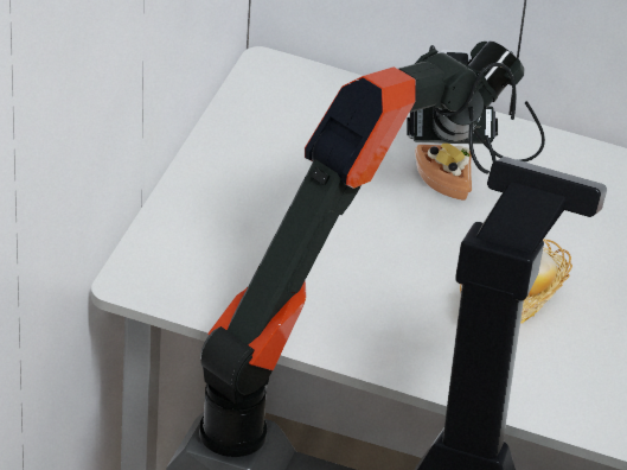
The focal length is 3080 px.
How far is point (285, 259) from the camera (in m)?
3.949
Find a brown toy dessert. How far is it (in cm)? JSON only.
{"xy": [455, 162], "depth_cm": 428.7}
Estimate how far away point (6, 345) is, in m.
3.885
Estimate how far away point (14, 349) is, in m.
3.919
